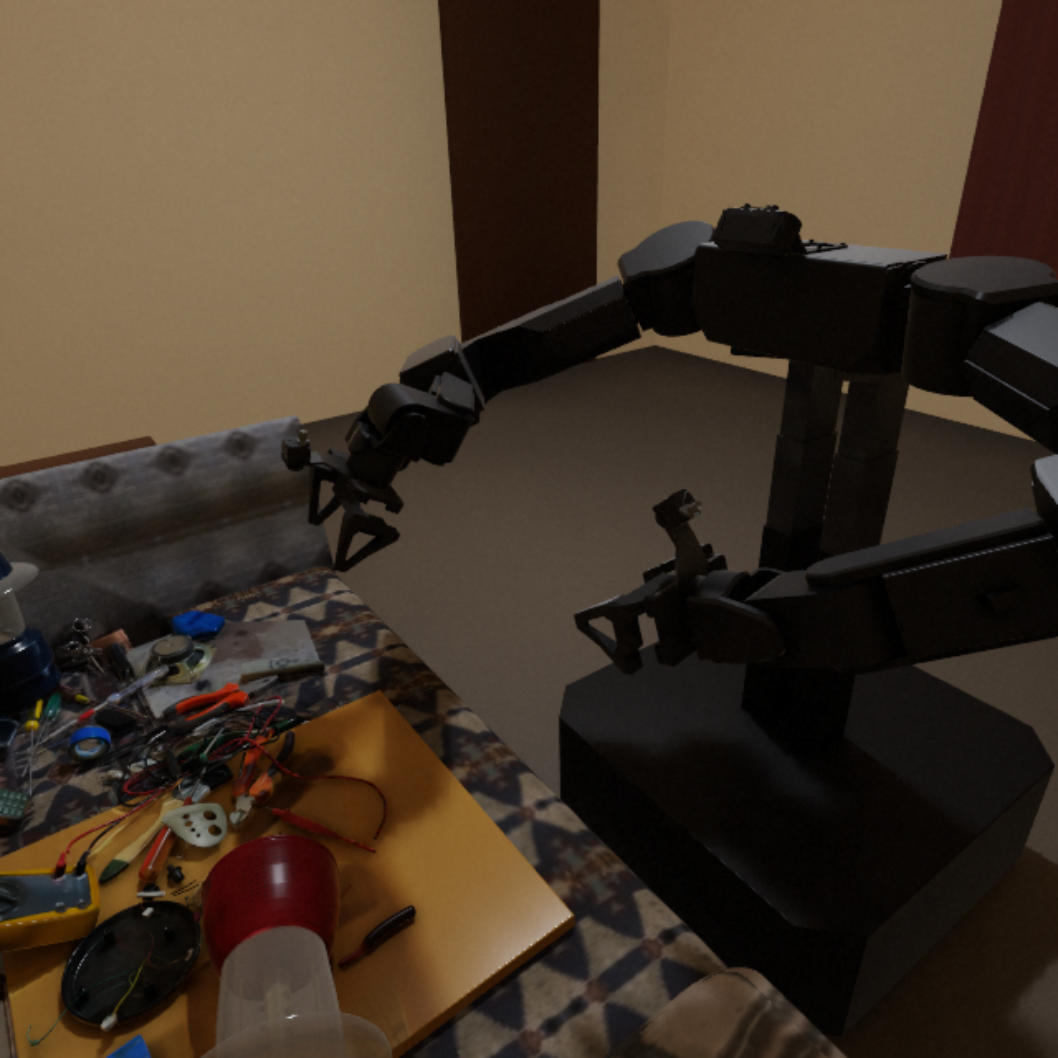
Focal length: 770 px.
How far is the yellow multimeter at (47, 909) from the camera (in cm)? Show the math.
True size ≈ 7.8 cm
Edges: (40, 868), (54, 943)
Apparent size = √((54 - 40)² + (943 - 868)²) = 76 px
Depth = focal length × true size / apparent size = 770 × 7.8 / 76 = 79.0 cm
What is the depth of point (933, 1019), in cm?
108.5
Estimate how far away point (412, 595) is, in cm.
214.2
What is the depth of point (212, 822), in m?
0.861
